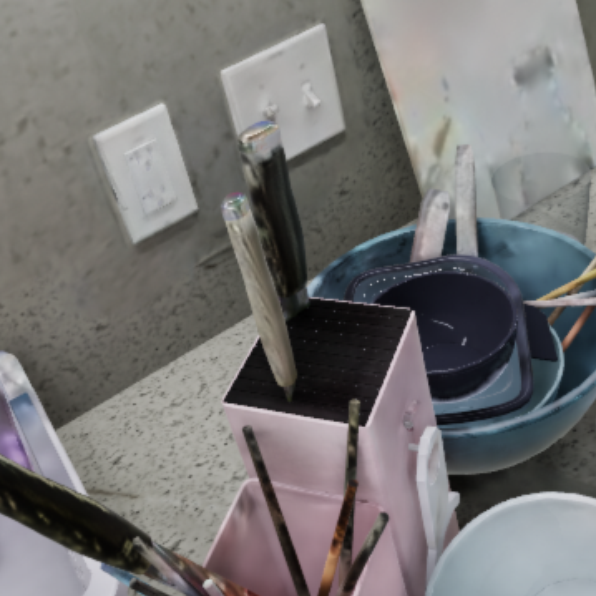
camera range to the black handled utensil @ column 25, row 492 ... 0.419m.
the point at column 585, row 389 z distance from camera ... 0.631m.
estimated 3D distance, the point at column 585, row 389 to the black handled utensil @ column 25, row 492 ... 0.383m.
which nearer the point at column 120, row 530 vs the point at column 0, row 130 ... The point at column 120, row 530.
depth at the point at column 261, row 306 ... 0.471m.
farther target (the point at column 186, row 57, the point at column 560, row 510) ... The point at column 186, row 57.
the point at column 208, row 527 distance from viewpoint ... 0.748m.
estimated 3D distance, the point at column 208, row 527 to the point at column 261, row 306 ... 0.333m.
